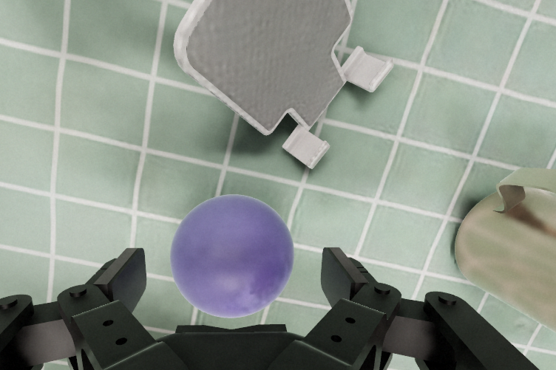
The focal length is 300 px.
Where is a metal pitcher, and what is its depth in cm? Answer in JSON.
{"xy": [555, 245], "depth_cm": 13.8}
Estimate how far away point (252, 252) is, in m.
0.130
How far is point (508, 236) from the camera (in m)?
0.159
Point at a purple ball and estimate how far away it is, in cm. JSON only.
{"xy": [222, 239], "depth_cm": 13.0}
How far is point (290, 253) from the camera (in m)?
0.144
